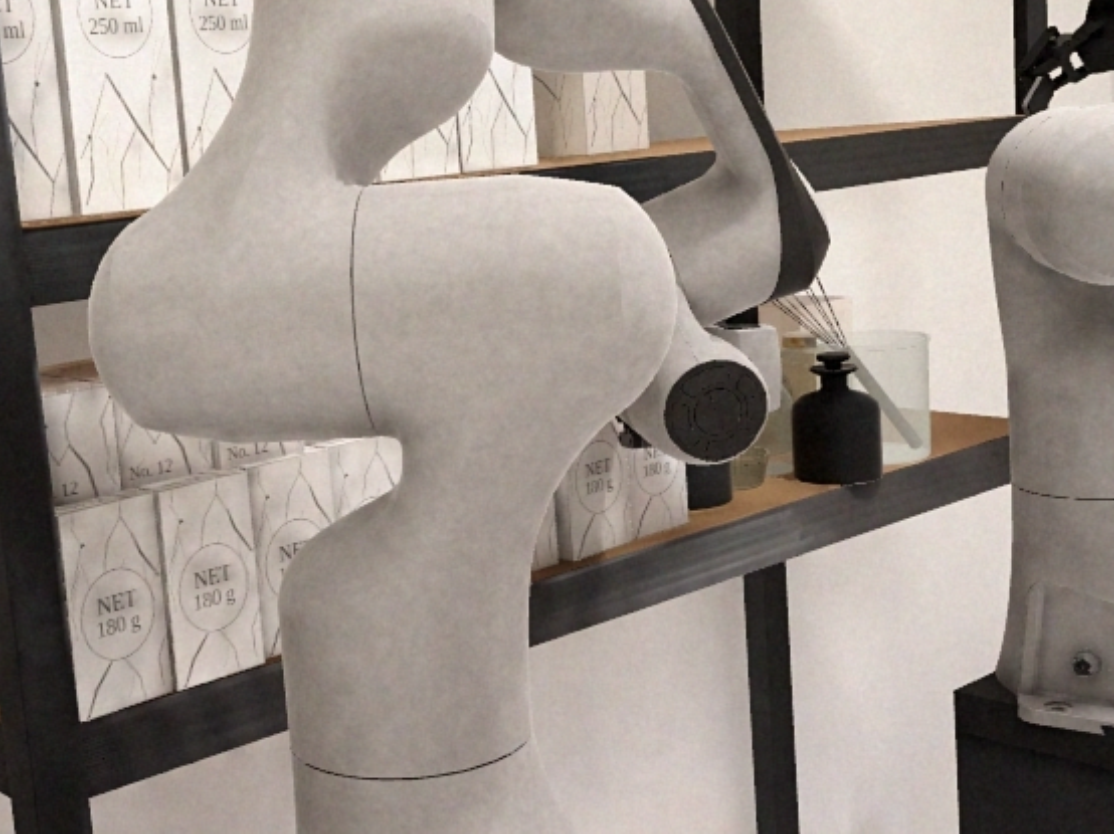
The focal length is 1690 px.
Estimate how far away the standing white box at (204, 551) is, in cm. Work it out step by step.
Real span ≈ 14.7 cm
Edges: (191, 474), (226, 675)
Span in pixels = √((226 - 191)² + (675 - 474)²) = 204 px
Distance = focal length · real span / span in pixels = 1690 · 14.7 / 204 = 121.8 cm
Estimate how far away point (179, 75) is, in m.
1.206
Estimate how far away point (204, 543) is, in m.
1.186
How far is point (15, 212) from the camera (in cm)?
108.4
